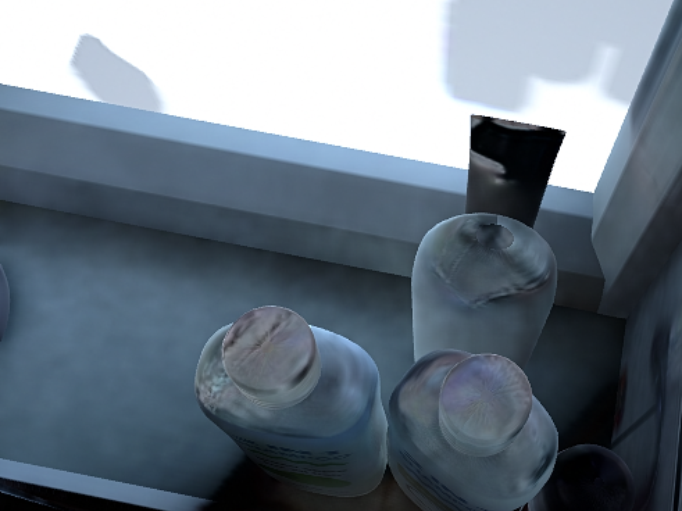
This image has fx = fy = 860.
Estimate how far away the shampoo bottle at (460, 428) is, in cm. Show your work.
Physical size: about 6.3 cm
Edges: (411, 365), (521, 506)
Size in pixels = sqrt((521 - 411)^2 + (506 - 365)^2) = 179 px
Depth = focal length * physical size / size in pixels = 860 * 6.3 / 179 = 30.3 cm
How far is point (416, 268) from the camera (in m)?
0.34
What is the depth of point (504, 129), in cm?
30.5
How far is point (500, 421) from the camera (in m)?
0.27
